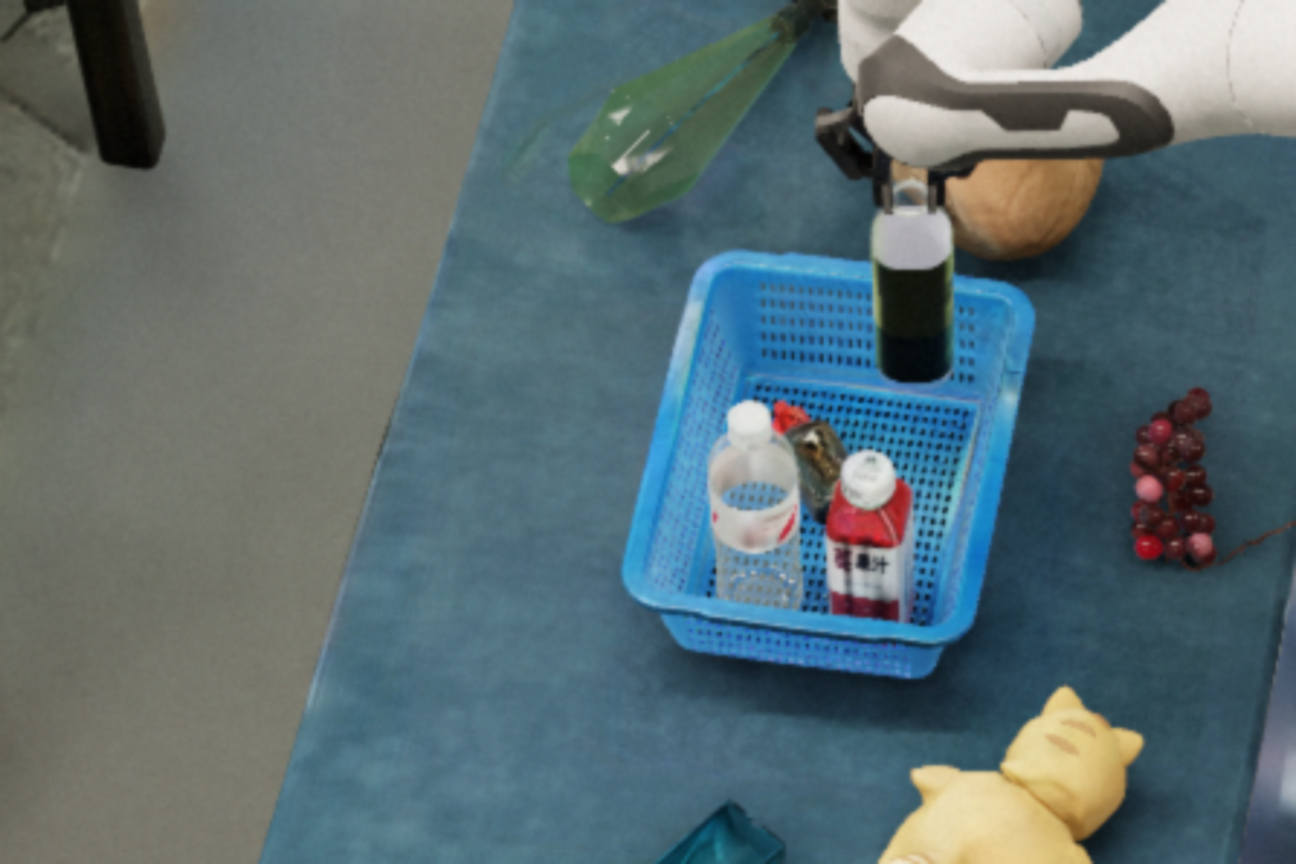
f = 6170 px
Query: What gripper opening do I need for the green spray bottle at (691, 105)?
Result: 8 centimetres
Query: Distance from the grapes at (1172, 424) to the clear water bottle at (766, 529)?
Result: 35 centimetres
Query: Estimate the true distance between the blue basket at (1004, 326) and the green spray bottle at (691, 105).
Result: 34 centimetres
